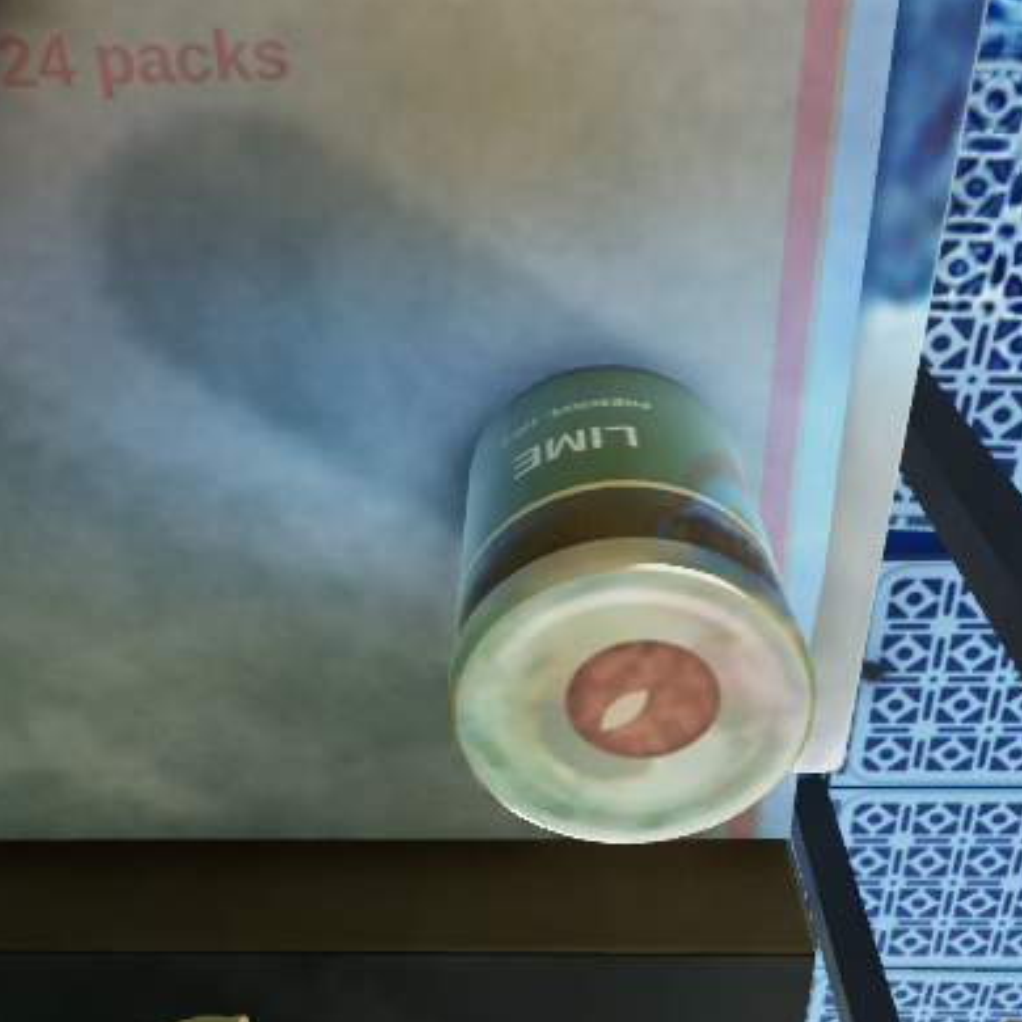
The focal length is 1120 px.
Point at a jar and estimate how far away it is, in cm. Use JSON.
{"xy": [635, 706], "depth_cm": 14.6}
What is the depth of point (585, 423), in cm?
17.0
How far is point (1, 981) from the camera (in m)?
0.24
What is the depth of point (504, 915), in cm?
23.5
